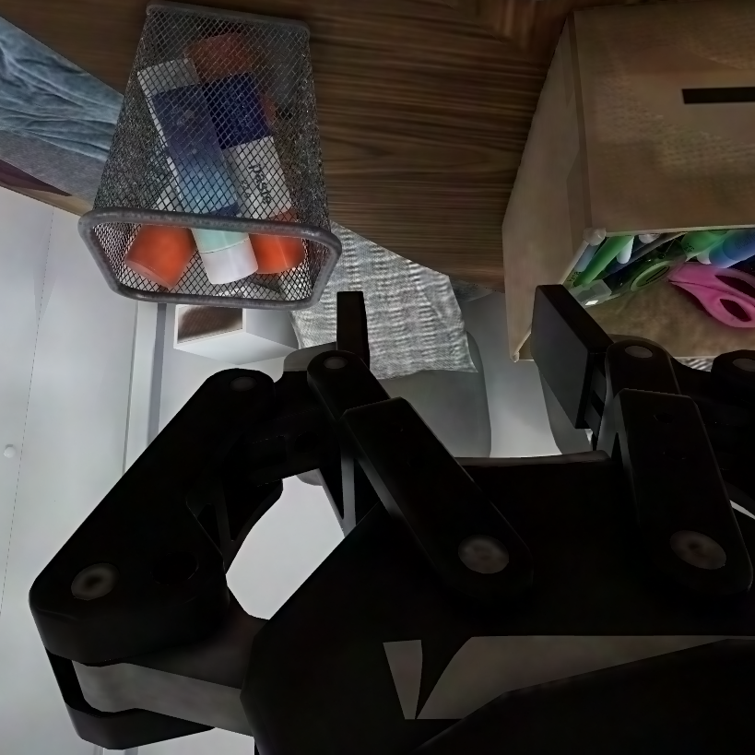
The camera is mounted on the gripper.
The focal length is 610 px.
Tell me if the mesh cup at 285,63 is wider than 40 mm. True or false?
true
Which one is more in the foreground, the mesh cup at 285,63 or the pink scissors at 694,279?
That would be the mesh cup.
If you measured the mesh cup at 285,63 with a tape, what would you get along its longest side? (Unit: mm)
My estimate is 134 mm.
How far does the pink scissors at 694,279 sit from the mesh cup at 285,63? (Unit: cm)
Roughly 31.9 cm.
